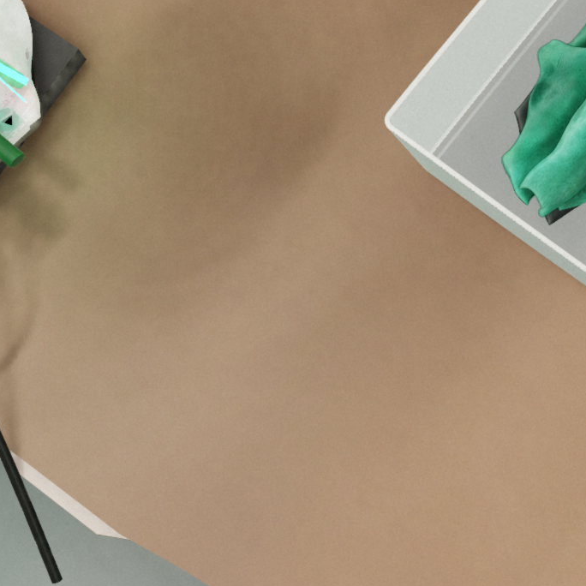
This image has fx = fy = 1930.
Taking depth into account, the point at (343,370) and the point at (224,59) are 0.8 ft apart.
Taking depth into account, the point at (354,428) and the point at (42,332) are 0.7 ft apart.
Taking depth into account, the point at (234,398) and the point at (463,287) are 0.6 ft apart.
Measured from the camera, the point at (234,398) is 4.3 ft away.
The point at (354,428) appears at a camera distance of 4.2 ft.
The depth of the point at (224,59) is 4.5 ft.
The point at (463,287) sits 4.2 ft from the camera.
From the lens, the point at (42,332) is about 4.4 ft away.
